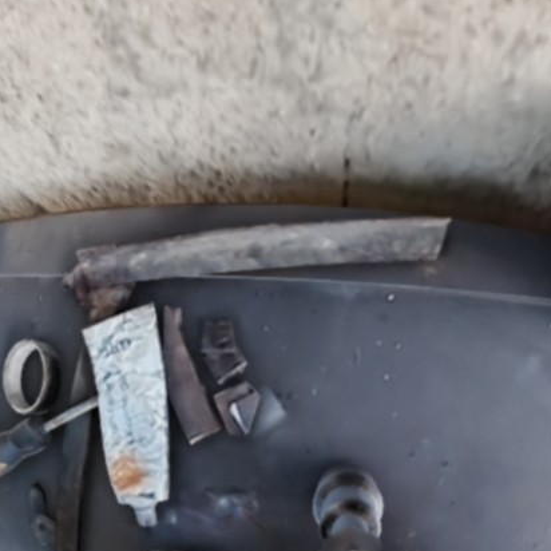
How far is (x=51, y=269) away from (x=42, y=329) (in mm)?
46

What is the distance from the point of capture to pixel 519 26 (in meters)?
0.12

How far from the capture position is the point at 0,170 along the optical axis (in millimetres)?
292

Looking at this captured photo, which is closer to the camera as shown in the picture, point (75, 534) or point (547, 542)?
point (547, 542)

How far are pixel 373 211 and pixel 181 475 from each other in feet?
0.65

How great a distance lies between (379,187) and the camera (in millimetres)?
273

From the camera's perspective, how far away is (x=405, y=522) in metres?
0.15

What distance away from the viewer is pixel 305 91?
198 mm

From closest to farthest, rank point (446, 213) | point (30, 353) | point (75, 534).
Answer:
point (75, 534) → point (30, 353) → point (446, 213)

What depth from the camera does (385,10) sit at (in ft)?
0.45

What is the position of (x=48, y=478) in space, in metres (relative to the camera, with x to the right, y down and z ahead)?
(-0.172, 0.133, 0.199)

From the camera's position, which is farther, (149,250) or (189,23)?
(149,250)

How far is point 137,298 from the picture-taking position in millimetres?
232

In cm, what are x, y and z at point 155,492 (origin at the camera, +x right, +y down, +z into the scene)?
(-7.2, 11.5, 16.8)

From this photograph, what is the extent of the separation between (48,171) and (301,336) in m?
0.29

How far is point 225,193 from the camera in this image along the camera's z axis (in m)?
0.31

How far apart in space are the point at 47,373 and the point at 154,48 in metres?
0.21
